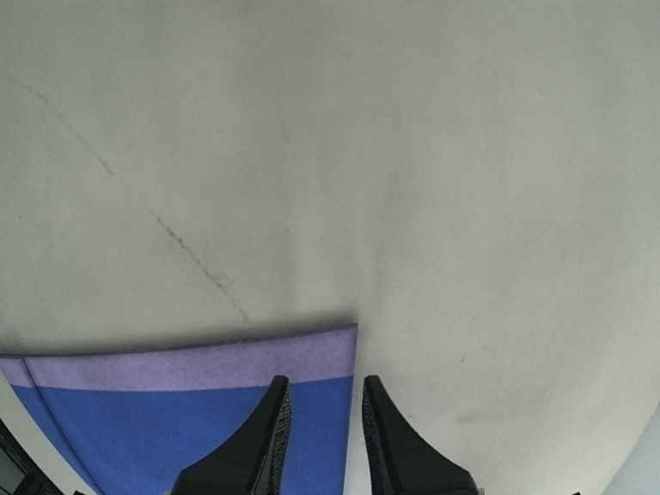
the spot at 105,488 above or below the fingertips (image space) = below
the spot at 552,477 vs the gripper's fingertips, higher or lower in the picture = lower
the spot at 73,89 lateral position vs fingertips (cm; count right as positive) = -12.2
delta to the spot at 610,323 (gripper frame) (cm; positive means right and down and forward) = 17.2, -1.4, 1.7
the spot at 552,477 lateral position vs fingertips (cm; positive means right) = 20.2
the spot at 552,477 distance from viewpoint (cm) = 20.2
